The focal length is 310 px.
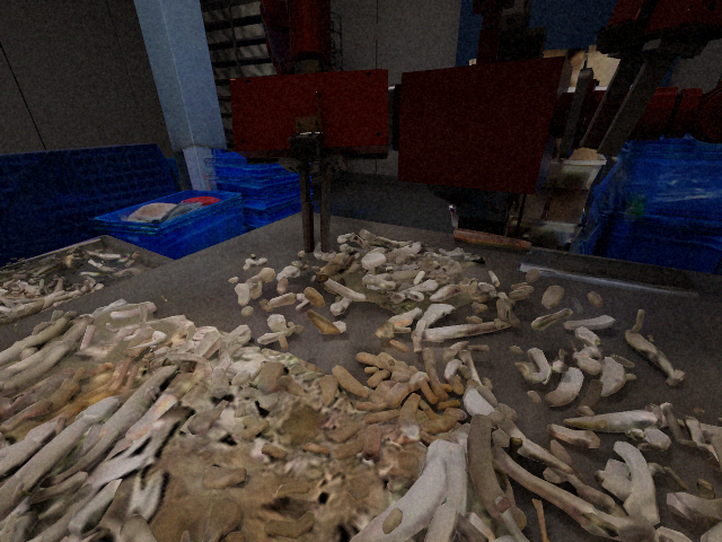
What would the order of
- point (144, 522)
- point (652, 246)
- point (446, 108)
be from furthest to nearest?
point (652, 246)
point (446, 108)
point (144, 522)

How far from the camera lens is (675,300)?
35.6 cm

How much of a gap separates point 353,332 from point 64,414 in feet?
0.743

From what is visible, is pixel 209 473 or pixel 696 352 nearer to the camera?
pixel 209 473

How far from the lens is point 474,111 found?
61.3cm

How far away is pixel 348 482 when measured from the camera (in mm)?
174

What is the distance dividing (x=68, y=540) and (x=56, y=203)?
82.01 inches

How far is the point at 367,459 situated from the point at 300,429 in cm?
5.3

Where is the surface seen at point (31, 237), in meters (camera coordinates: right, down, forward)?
(-1.573, -0.159, 1.484)

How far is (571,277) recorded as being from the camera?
0.408m

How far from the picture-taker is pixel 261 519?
164mm

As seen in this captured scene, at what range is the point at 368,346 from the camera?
292 millimetres

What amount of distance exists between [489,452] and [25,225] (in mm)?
2140

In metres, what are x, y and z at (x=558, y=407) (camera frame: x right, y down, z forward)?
(0.145, 0.100, 0.228)

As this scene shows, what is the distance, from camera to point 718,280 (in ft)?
1.305

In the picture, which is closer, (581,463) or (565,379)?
(581,463)

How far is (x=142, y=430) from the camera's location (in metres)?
0.201
